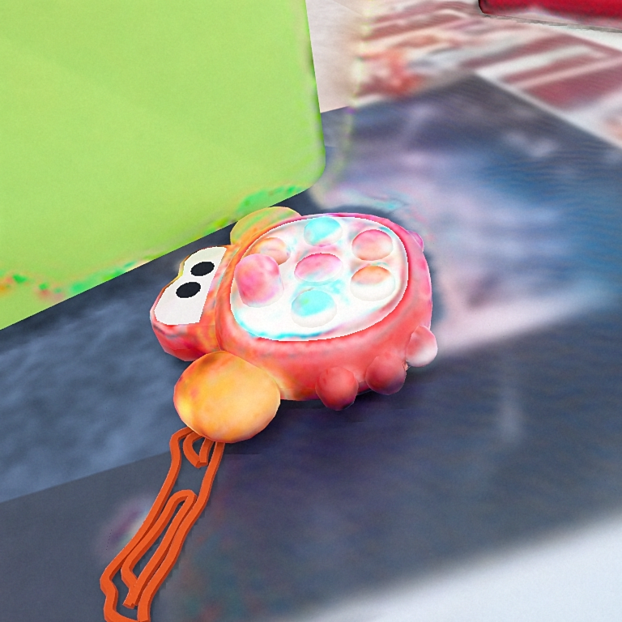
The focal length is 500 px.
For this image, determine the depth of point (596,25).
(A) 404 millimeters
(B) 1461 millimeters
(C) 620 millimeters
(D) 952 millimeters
A
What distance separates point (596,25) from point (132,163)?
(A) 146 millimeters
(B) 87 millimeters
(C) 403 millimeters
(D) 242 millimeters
C
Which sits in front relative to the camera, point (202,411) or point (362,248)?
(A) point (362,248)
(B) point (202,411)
B
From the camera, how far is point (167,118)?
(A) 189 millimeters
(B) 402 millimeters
A
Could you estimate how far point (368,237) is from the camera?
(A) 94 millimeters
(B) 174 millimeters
B
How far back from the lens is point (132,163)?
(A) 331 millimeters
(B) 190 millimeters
B
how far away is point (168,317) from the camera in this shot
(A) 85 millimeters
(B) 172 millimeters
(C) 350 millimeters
B
